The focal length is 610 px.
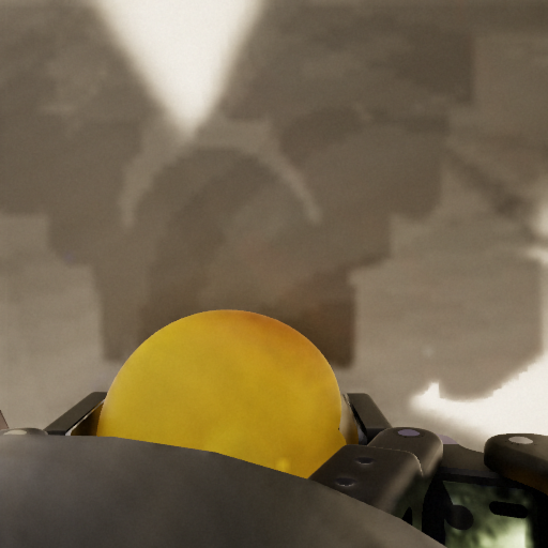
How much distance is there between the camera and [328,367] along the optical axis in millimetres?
141

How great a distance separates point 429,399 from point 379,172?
0.068 m

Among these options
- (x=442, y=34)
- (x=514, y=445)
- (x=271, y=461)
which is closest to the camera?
(x=514, y=445)

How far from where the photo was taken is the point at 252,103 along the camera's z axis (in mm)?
175

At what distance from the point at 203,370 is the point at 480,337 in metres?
0.091

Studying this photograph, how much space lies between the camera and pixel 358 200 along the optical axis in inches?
6.93

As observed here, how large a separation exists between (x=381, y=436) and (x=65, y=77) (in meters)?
0.135

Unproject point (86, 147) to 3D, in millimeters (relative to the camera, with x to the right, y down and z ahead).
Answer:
(-55, -37, 176)

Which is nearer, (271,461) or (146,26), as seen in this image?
(271,461)

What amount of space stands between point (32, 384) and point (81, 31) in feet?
0.340

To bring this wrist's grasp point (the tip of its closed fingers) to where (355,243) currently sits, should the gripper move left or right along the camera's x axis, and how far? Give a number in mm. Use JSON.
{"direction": "right", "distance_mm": 35}

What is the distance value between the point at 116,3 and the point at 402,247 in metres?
0.109

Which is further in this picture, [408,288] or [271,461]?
[408,288]

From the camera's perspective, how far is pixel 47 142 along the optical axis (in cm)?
17.6

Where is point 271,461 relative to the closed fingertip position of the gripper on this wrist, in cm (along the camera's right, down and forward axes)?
(1.1, -0.3, -3.8)

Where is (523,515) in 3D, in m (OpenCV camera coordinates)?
(0.041, 0.040, 0.100)

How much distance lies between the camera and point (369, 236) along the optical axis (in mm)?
176

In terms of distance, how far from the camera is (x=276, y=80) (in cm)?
17.5

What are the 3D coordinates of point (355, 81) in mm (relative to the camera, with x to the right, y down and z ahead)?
(24, -55, 175)

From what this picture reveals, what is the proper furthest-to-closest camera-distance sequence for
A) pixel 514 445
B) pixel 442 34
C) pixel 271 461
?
1. pixel 442 34
2. pixel 271 461
3. pixel 514 445

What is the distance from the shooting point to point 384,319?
0.177 meters

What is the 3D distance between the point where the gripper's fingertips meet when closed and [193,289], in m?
0.042

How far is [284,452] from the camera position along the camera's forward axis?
0.406 feet

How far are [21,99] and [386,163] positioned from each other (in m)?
0.107

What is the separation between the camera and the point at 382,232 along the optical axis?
176mm
